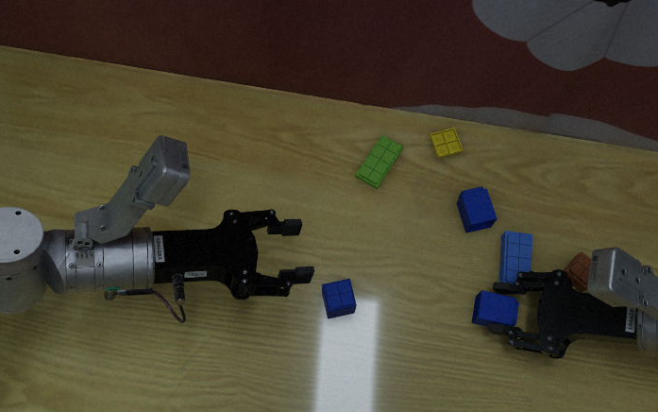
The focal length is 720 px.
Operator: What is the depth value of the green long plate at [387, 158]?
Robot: The camera sees the green long plate at [387, 158] at a depth of 34.0 inches.
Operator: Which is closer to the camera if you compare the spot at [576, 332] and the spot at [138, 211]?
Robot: From the camera's viewpoint, the closer of the spot at [576, 332] and the spot at [138, 211] is the spot at [138, 211].
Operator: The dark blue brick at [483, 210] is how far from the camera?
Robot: From where the picture was taken, the dark blue brick at [483, 210] is about 32.4 inches away.
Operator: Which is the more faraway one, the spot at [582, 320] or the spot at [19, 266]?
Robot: As for the spot at [582, 320] and the spot at [19, 266], the farther away is the spot at [582, 320].
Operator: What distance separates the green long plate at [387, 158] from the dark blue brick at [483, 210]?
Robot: The real-world distance between the green long plate at [387, 158] and the dark blue brick at [483, 210] is approximately 5.1 inches.
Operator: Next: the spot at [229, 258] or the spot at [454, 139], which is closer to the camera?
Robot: In this photo, of the spot at [229, 258] and the spot at [454, 139], the one closer to the camera is the spot at [229, 258].
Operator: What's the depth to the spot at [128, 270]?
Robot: The spot at [128, 270] sits 24.9 inches from the camera.
